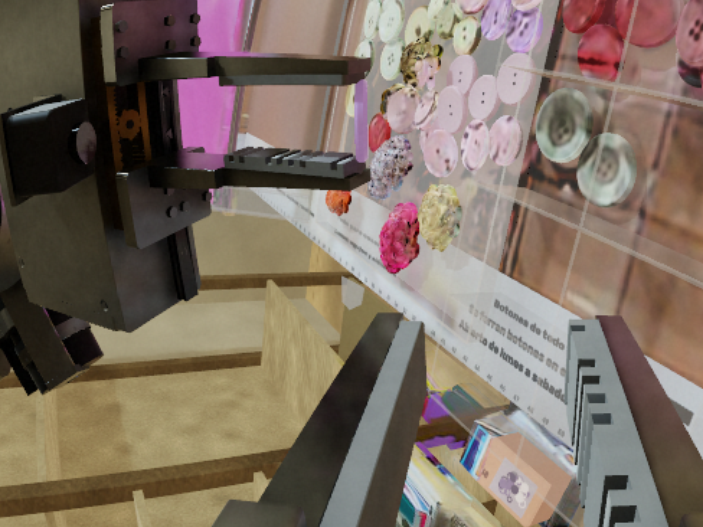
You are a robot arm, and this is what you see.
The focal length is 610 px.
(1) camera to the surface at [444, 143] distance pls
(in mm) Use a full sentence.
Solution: The distance between the lens and the surface at [444, 143] is 292 mm.
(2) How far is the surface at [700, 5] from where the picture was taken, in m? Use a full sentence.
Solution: Looking through the camera, the surface at [700, 5] is about 0.158 m away.
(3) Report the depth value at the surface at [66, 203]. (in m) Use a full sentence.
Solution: The estimated depth of the surface at [66, 203] from the camera is 0.206 m.
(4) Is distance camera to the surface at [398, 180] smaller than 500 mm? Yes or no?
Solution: Yes.
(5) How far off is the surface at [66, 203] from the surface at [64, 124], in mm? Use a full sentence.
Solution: Measured in 3D, the distance from the surface at [64, 124] to the surface at [66, 203] is 52 mm.
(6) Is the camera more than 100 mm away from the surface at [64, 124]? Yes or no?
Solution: Yes.
